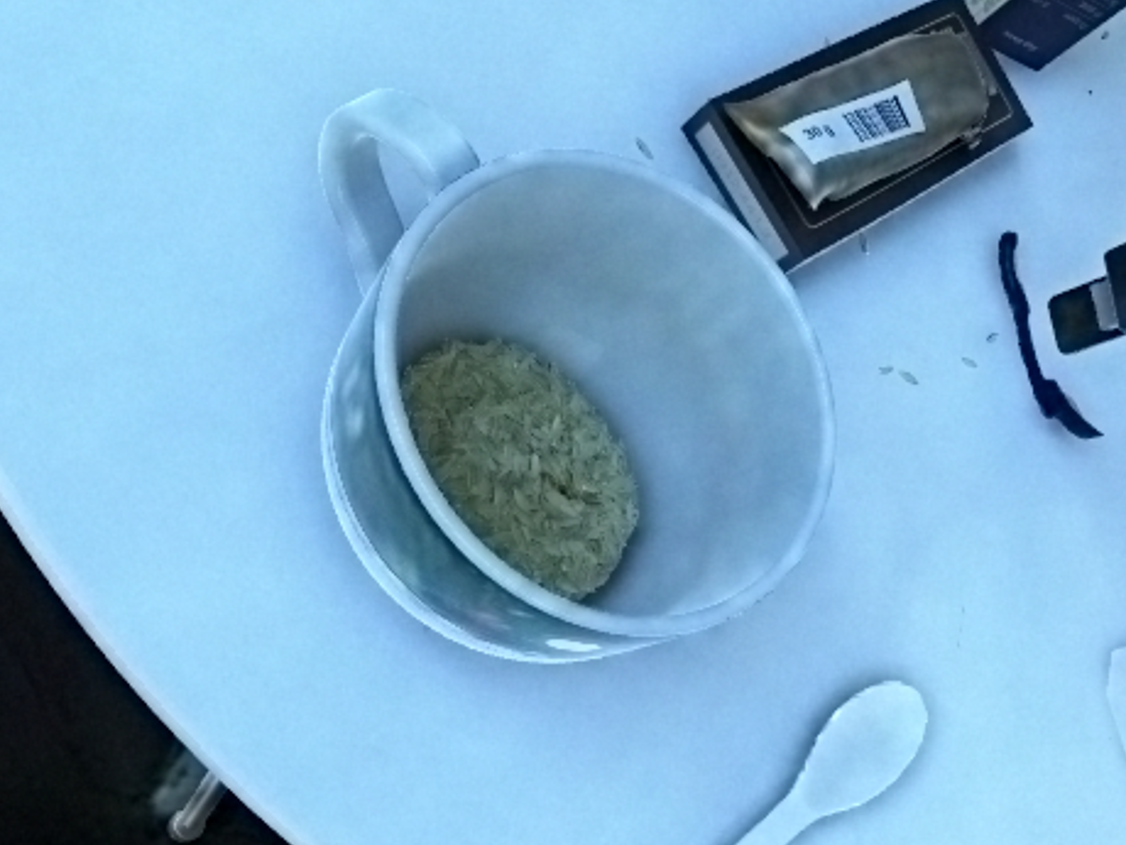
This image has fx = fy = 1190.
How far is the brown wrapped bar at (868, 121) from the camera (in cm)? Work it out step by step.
Physical size ≈ 4.2 cm
Edge pixels: (846, 61), (888, 175)
Size in the image = √((888 − 846)² + (175 − 61)²) = 121 px
Depth = focal length × physical size ÷ size in the image = 1190 × 4.2 ÷ 121 = 41.3 cm
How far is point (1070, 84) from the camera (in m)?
0.548
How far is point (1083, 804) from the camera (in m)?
0.456
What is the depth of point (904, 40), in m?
0.433
